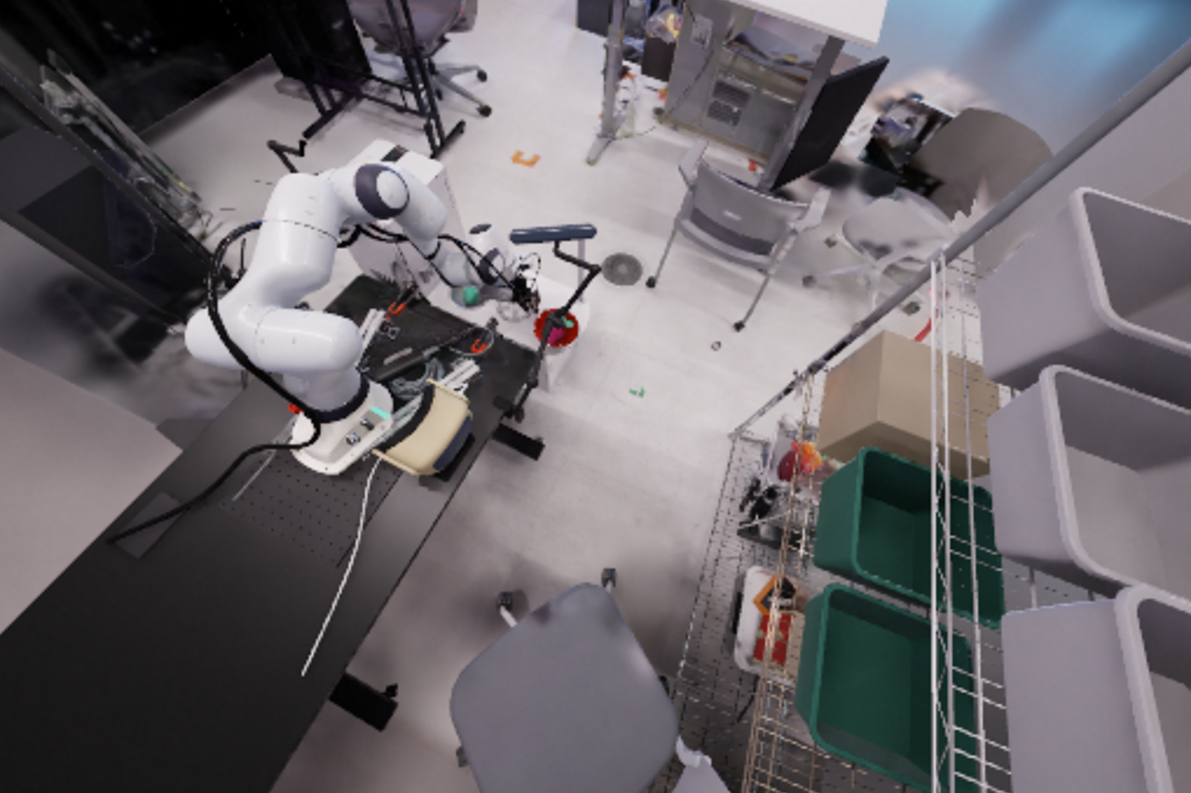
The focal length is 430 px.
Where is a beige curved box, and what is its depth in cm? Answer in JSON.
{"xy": [436, 408], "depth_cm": 96.0}
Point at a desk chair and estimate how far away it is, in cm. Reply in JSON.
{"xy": [529, 709], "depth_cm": 106.3}
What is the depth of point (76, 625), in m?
0.829
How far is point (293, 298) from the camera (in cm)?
77.5
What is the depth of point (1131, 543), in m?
0.612
